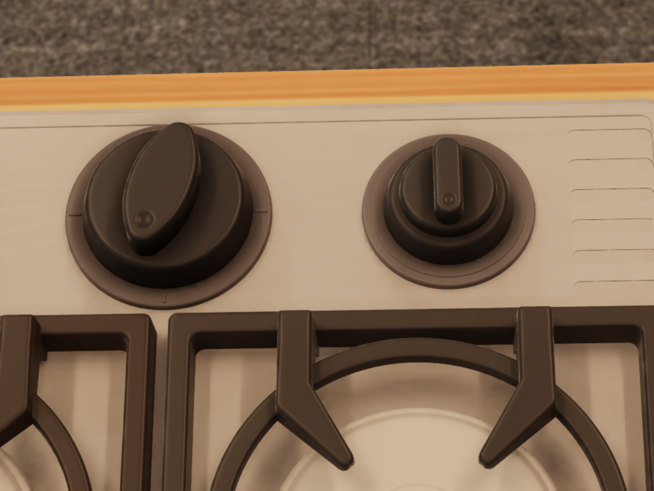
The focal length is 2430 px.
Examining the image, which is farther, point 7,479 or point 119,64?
point 119,64

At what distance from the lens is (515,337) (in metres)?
0.66

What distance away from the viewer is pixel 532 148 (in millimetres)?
690

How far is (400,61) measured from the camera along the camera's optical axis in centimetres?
132.9

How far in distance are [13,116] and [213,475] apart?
12.7 cm

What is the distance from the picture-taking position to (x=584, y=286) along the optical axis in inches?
26.36

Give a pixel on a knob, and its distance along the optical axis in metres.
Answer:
[155, 228], 0.659 metres

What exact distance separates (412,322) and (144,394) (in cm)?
7.5

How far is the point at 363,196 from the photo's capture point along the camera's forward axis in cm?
68.4

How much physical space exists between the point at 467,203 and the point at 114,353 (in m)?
0.10

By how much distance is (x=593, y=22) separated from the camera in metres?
1.33

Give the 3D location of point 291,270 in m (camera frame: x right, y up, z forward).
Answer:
(-0.010, -0.007, 0.676)

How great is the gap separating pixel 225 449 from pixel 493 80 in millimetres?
142

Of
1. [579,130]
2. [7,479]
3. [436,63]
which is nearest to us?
[7,479]

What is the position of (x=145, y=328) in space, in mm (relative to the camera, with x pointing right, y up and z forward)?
(-49, -23, 659)

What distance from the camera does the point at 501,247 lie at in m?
0.67

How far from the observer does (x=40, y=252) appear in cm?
68.3

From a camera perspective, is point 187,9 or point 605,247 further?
point 187,9
